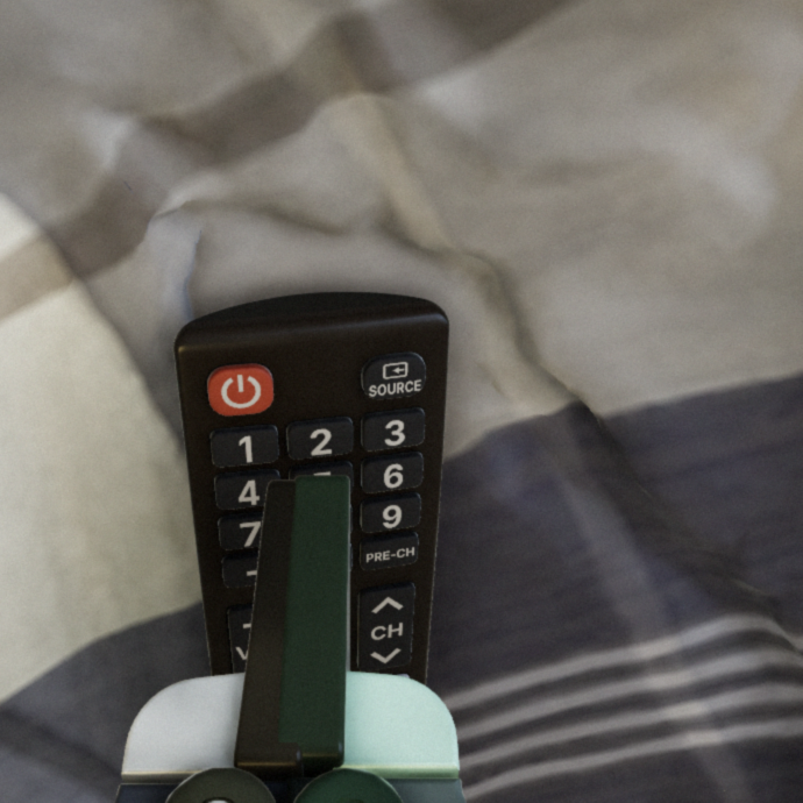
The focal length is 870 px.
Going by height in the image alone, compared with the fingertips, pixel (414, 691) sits lower.
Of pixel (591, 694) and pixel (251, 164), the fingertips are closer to pixel (251, 164).
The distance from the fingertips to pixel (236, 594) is 4 centimeters.
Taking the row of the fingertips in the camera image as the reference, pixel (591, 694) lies below it.
